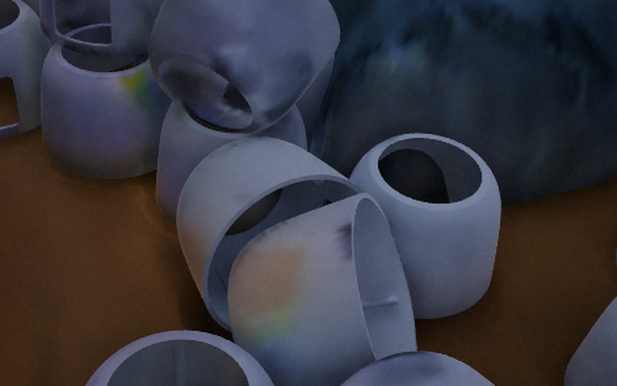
> How far away from the viewer does the white housing near (462, 271) sit?
0.291 m
> Find the real distance, not the image one, between the white housing near (462, 271) and the point at (561, 41).
0.113 m
> If I drew a straight line from the point at (424, 3) to the point at (171, 194), how long would it be?
0.128 m
> Tell me how far into the scene the point at (433, 265) sits, measured from the camera.
0.286 m
> Calculate the distance from the point at (385, 158) to the point at (433, 265).
0.057 m
> Is the point at (171, 194) nearer the camera than the point at (445, 368), or is it the reverse?
The point at (445, 368)
> Estimate the distance between the camera and the point at (37, 221).
0.326 m
> What depth would a depth sensor at the camera report for the point at (385, 158)?
0.324 m
